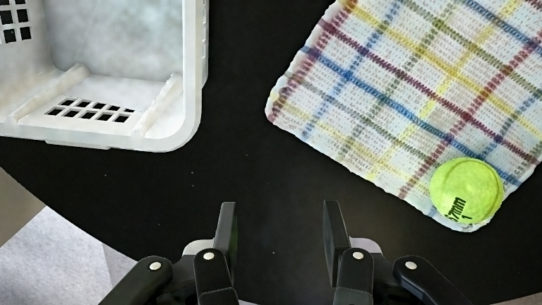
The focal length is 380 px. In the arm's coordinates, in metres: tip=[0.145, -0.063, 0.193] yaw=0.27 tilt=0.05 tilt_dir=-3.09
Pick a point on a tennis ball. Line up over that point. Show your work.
Tennis ball: at (454, 181)
Where the gripper would land: (287, 96)
Gap right in the picture ≈ 0.161 m
Gap up in the picture ≈ -0.067 m
Picture right, in the arm's axes = (cos(yaw), sin(yaw)) = (cos(0.27), sin(0.27)) = (0.964, 0.267)
Picture up, in the arm's axes = (-sin(yaw), cos(yaw)) = (-0.267, 0.964)
Move = gap right · picture right + gap up · picture up = 0.161 · (0.964, 0.267) + (-0.067) · (-0.267, 0.964) = (0.173, -0.022) m
Target = tip + move = (0.145, -0.063) + (0.173, -0.022) = (0.318, -0.085) m
Distance to move = √(0.173² + (-0.022)²) = 0.174 m
Lined up before moving (within 0.02 m)? 0.174 ≥ 0.02, so no
